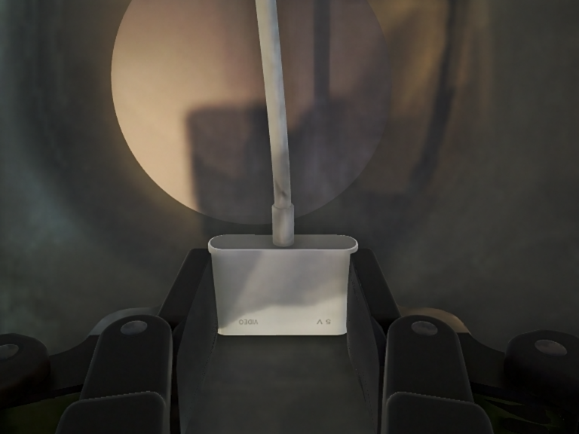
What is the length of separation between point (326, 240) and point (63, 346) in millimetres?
75

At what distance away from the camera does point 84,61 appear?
0.129 meters

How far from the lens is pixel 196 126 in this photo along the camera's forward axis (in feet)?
0.449

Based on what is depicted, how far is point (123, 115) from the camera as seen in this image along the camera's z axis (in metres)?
0.136

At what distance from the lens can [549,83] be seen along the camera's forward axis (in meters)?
0.111

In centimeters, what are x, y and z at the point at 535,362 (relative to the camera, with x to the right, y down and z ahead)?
(3.7, 2.2, 6.9)

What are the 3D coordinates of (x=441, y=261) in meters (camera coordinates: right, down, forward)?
(0.043, 0.013, 0.132)

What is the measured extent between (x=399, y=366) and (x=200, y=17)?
104mm

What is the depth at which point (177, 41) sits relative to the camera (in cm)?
12.9

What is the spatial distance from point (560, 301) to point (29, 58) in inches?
5.78

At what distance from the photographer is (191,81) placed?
5.22 inches

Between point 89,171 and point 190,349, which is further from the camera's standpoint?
point 89,171

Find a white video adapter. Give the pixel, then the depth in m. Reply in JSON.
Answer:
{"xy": [294, 282], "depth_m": 0.117}

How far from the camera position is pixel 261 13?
9.1 cm

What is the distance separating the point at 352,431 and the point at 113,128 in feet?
0.352

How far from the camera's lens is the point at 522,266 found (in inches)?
4.59

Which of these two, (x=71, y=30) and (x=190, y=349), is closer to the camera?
(x=190, y=349)

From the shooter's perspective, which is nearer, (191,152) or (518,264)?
(518,264)
